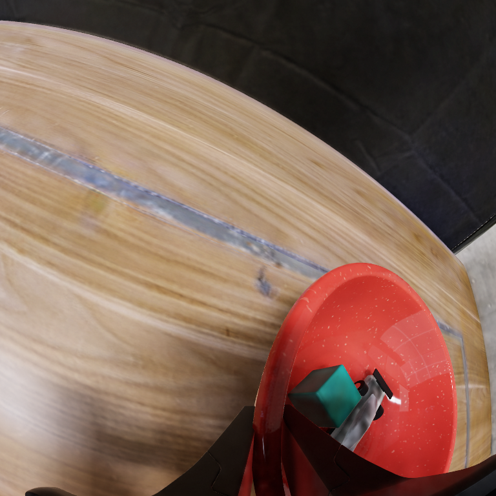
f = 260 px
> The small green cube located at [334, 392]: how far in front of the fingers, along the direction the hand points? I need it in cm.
2.5 cm
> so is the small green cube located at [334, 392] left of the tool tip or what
Nope
